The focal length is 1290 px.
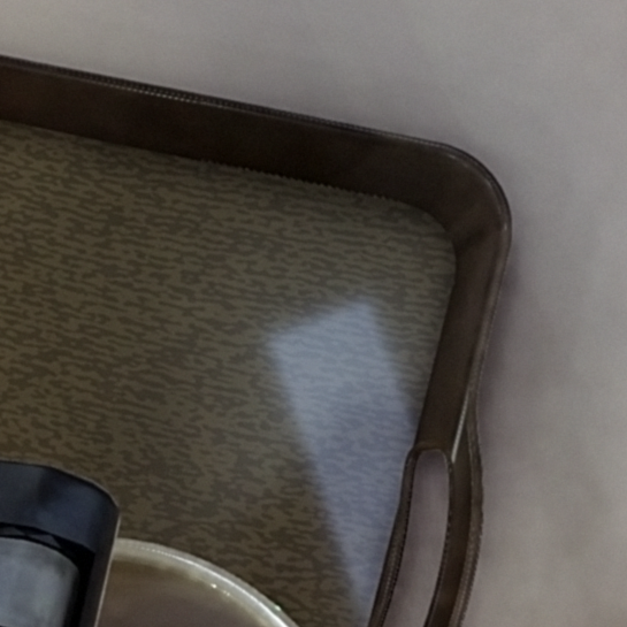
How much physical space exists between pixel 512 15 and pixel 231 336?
0.523 feet

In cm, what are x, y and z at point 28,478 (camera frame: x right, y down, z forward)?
(-2.9, 1.7, 12.9)

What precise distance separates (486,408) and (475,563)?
0.067 meters

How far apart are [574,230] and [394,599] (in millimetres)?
142

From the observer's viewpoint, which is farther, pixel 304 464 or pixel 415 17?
pixel 415 17

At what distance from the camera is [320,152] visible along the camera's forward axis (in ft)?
1.483

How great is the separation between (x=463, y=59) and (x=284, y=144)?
7.7cm

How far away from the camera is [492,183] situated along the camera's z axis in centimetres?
43.2

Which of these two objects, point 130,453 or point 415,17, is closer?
point 130,453

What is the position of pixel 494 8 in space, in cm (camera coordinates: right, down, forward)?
(6.7, -11.4, 48.0)

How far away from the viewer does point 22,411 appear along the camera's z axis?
45.2 cm

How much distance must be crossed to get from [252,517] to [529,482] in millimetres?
93

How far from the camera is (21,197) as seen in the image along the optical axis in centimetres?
47.5

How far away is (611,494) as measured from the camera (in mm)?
426

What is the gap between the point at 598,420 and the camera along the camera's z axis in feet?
1.421

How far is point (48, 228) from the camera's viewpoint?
47.1cm

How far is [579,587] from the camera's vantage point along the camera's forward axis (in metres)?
0.419

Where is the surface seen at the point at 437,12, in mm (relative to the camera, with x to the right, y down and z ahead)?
(47, -113, 482)

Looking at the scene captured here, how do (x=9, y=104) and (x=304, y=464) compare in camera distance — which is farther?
(x=9, y=104)

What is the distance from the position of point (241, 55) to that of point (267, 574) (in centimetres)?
19.3

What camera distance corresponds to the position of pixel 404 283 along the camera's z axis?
1.477 feet
